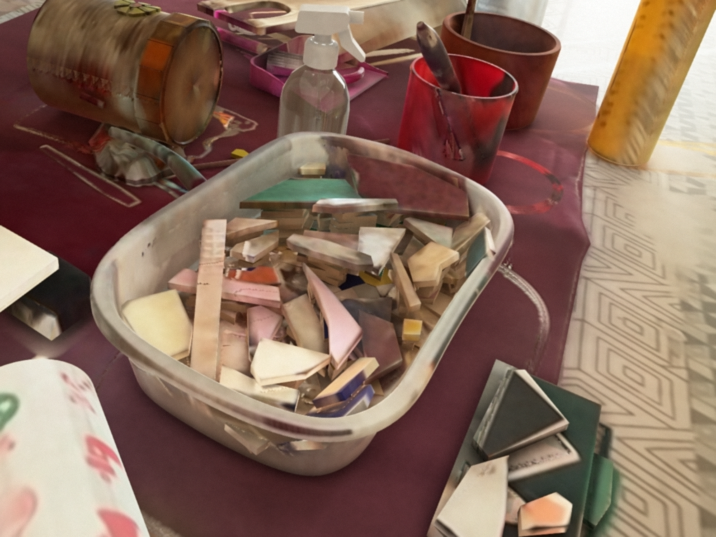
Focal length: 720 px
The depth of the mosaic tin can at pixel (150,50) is 22.3 inches.
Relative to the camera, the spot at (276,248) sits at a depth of 20.0 inches.
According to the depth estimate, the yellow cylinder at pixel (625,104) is 27.8 inches from the camera.
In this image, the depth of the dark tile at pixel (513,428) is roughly 16.0 inches.
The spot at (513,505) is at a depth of 14.7 inches.
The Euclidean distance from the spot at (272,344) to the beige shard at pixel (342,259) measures 3.7 inches.
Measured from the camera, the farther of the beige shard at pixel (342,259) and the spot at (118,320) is the beige shard at pixel (342,259).
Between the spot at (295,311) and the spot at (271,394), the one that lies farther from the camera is the spot at (295,311).
